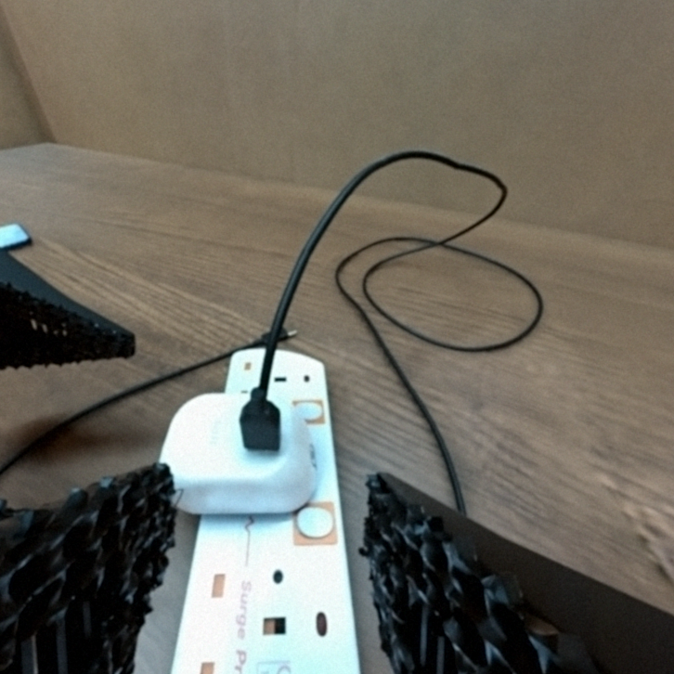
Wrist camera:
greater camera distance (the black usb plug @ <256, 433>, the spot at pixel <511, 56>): the spot at pixel <511, 56>
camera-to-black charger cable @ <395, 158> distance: 0.134 meters
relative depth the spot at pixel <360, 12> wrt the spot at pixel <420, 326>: 0.074 meters
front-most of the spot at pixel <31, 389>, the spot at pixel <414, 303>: the spot at pixel <31, 389>
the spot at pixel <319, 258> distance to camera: 0.356 meters
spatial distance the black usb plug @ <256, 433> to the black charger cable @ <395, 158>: 0.134 meters
